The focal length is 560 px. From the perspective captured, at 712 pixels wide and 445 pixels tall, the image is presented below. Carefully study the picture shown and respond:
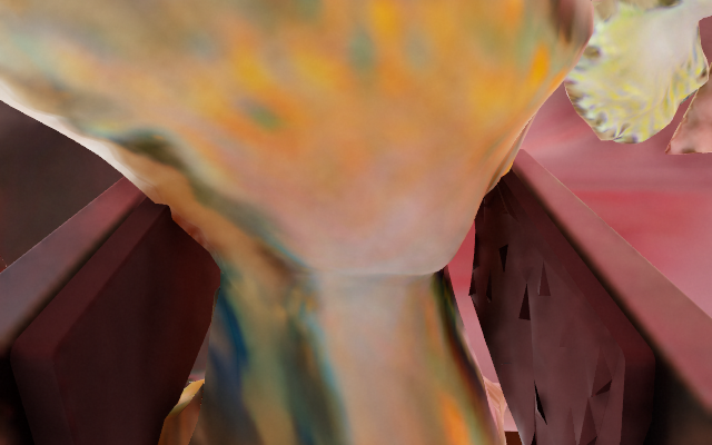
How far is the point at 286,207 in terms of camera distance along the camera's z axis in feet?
0.179

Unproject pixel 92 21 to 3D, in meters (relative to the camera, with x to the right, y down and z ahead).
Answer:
(-0.020, -0.015, 0.042)

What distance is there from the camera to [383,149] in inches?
1.95

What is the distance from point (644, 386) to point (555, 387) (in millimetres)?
11

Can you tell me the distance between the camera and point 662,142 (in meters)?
0.209

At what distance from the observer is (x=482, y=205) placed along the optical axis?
74 millimetres

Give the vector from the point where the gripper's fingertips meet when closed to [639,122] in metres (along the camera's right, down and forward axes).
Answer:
(0.098, -0.034, 0.111)

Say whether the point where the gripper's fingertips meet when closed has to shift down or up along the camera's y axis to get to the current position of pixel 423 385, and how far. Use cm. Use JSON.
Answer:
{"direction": "down", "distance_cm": 1.9}

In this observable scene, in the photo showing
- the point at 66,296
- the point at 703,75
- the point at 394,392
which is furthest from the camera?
the point at 703,75

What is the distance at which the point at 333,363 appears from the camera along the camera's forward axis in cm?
6.1

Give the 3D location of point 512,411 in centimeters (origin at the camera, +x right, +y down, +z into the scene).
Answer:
(1.6, 2.0, 5.8)

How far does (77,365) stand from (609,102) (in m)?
0.183

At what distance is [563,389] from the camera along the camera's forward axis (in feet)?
0.147

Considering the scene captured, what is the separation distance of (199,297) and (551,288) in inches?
1.63

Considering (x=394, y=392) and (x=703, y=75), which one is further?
(x=703, y=75)

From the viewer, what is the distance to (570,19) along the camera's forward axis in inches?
2.00

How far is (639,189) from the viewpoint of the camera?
20.8 centimetres

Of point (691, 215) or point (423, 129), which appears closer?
point (423, 129)

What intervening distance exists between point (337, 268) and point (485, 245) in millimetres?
23

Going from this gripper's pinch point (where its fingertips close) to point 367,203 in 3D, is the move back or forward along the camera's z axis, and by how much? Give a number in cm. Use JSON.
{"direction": "back", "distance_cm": 2.6}

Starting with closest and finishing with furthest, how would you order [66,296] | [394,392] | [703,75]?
[66,296]
[394,392]
[703,75]

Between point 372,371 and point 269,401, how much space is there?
13 millimetres

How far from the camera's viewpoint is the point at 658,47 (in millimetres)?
177

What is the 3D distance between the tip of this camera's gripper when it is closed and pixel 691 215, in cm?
16.8

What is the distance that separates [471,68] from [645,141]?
19.2 centimetres

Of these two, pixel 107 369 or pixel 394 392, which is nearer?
pixel 107 369

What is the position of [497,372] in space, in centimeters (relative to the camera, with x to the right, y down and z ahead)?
(1.6, 1.7, 6.4)
